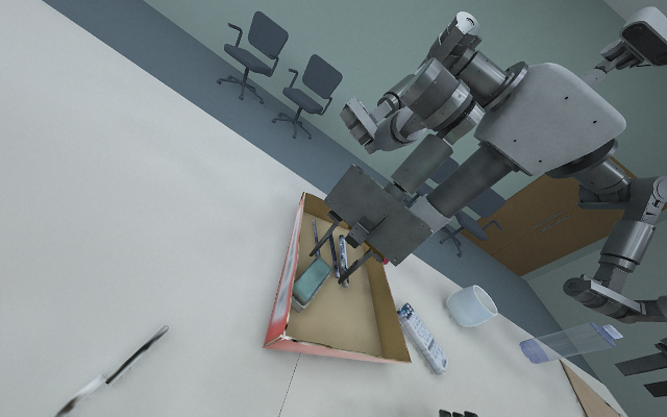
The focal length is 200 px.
1. Is the surface at (359, 128) out past 98 centimeters from the camera?
No
2. What's the depth of the green eraser at (305, 286) in this frame, in centimetres? Tell me briefly.
It's 35.7 centimeters away.
3. Between the white remote control at (428, 345) and the clear water bottle at (558, 345), what's closest to the camera? Tell me briefly.
Closer: the white remote control
4. The white mug at (479, 310) to the brown cardboard sheet at (593, 408), how far, in centimetres? Tell me briefly.
My estimate is 62.2 centimeters.
5. The brown cardboard sheet at (593, 408) or the surface at (549, 94), farther from camera? Tell me briefly.
The brown cardboard sheet at (593, 408) is the more distant one.
6. Is it the surface at (621, 236) or the white mug at (479, 310) that's farther from the camera? Tell me briefly.
The surface at (621, 236) is the farther one.
7. Find the distance between the surface at (646, 245) and the camera. [centimetres] Tell me briefly.
Roughly 58.0 centimeters from the viewpoint.
8. Need depth of the surface at (637, 42) from the camera. [centimetres] Tell me briefly.
It's 49.7 centimeters away.
